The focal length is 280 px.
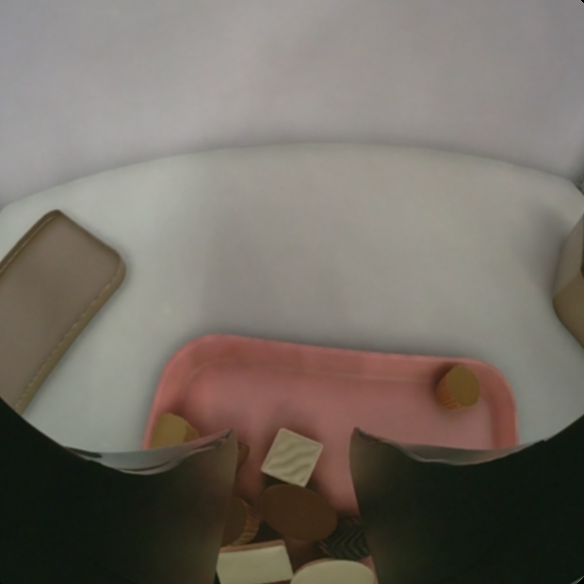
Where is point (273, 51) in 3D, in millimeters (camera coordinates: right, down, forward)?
(-18, -251, 220)

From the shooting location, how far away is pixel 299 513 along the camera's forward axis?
10.9 centimetres

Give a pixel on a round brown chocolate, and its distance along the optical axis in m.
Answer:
(462, 378), 0.142 m

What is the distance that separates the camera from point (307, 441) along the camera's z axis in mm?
128

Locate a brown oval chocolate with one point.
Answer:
[308,506]

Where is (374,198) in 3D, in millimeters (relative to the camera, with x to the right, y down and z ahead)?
(81, -92, 261)

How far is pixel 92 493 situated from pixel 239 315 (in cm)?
16.9

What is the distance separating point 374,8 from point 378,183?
0.202 m

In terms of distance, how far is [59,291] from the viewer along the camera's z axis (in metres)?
0.193

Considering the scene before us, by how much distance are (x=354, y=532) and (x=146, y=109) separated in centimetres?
41.1

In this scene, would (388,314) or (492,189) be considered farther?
(492,189)

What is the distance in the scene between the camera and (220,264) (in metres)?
0.212

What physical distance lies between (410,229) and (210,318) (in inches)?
7.35

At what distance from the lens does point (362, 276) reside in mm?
207

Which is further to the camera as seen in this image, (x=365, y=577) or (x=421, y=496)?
(x=365, y=577)

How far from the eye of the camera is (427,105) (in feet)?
0.918

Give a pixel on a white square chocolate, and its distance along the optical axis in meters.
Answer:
(284,465), 0.120 meters

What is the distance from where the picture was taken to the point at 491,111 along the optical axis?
0.277 metres

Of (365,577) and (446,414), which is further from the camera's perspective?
(446,414)

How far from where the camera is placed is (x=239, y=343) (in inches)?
6.30
